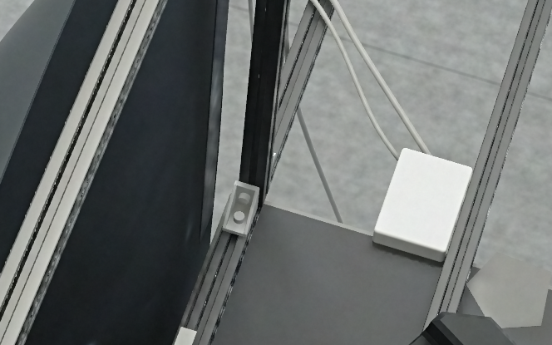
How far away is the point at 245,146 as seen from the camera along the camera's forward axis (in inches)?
82.93

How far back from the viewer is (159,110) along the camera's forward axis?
191.6 centimetres

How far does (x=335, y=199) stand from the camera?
3073mm

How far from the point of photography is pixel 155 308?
214.9cm

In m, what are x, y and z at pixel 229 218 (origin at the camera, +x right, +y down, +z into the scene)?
(-0.034, 0.034, 2.156)

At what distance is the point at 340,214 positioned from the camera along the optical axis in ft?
10.05

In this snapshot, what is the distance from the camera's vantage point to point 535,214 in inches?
121.16

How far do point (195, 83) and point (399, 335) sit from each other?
0.946 ft

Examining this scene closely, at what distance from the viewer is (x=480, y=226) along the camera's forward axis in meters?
2.17

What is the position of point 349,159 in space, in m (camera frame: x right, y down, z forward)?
(0.078, -0.014, 3.101)

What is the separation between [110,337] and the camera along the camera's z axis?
2.10 metres

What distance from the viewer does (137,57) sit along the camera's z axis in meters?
1.44

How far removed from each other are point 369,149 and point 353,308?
38.28 inches

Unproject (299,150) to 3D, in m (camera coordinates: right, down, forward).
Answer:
(0.025, -0.024, 3.103)

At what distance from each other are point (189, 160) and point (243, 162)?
94 millimetres
